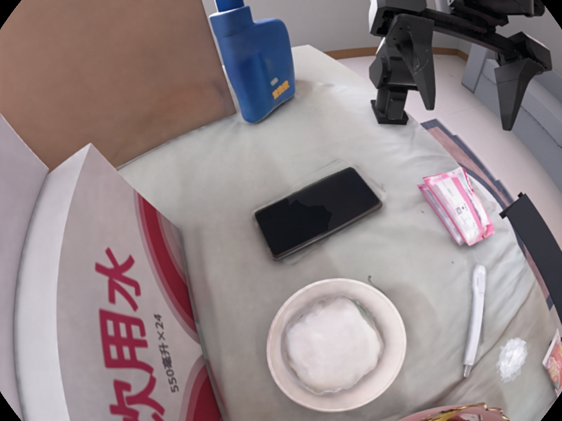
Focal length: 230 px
> Say which is nearer to the lens: pixel <306, 301> or the pink plastic packet seen at <448, 222>.
pixel <306, 301>
> Say which is nearer to the lens: the phone seen at <309, 210> or pixel <297, 176>.
phone seen at <309, 210>
> Say which is nearer to the lens: the crumpled plastic wrapper seen at <502, 348> or the blue detergent bottle seen at <256, 72>.
crumpled plastic wrapper
> Say which is nearer to the lens: pixel <298, 237> or pixel <179, 112>.
pixel <298, 237>
> How far back from the lens is pixel <249, 80> in m? Leave out the unit.
0.345
> What's the depth of pixel <158, 200> in this frame in m? Leave out the unit.
0.362
> Give me the direct distance from the pink plastic packet seen at <448, 222> to the blue detergent bottle seen at <256, 72>. In m, please. Leave out the unit.
0.376
> How far off is pixel <162, 104> from whoever took this picture in m? Leave out the unit.
0.376
